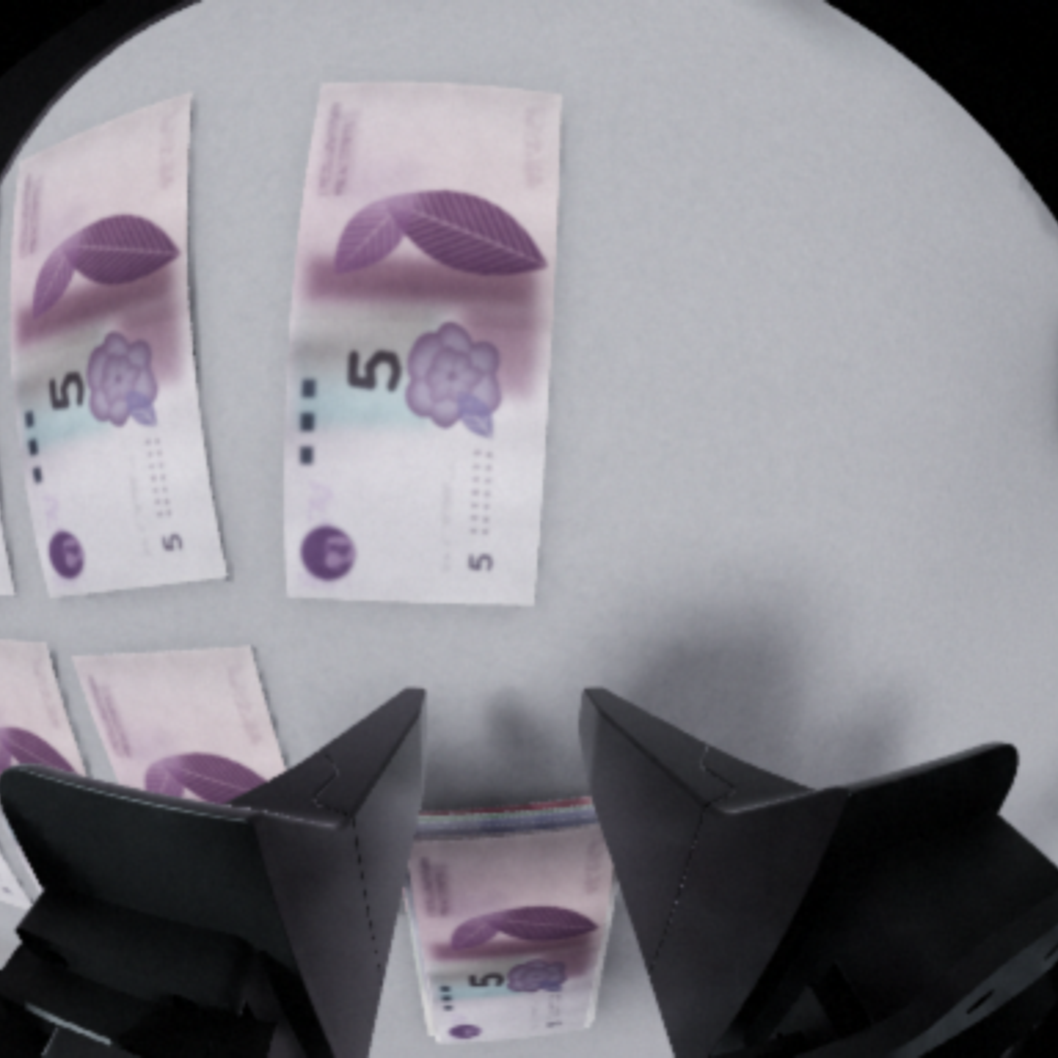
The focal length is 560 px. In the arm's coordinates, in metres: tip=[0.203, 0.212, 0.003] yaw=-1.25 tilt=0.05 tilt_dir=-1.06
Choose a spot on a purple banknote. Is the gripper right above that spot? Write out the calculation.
Purple banknote: pixel (469, 172)
Where the gripper would land: (488, 644)
Error right in the image ~ -0.008 m
Error up in the image ~ 0.121 m
Image right, in the arm's axes = (cos(yaw), sin(yaw)) = (cos(-1.25), sin(-1.25)) = (0.315, -0.949)
Image up, in the arm's axes = (-sin(yaw), cos(yaw)) = (0.949, 0.315)
Move = error right * image right + error up * image up = -0.008 * (0.315, -0.949) + 0.121 * (0.949, 0.315) = (0.112, 0.046) m
Target = tip + move = (0.203, 0.212) + (0.112, 0.046) = (0.315, 0.258) m
Distance to move = sqrt(0.112**2 + 0.046**2) = 0.121 m
Lined up (within 0.02 m)? 0.121 >= 0.02, so no
